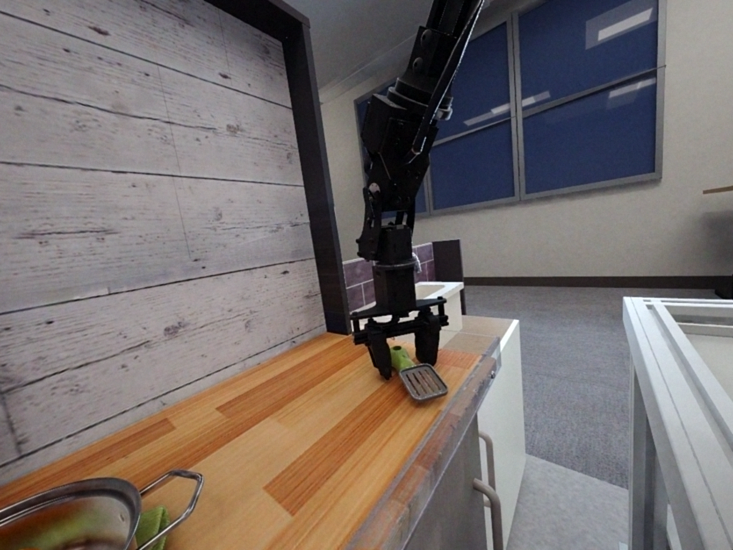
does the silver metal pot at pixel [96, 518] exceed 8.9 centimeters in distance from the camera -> Yes
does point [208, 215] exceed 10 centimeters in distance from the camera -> Yes
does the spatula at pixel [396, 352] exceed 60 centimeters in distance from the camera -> No
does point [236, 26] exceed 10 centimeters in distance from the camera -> Yes
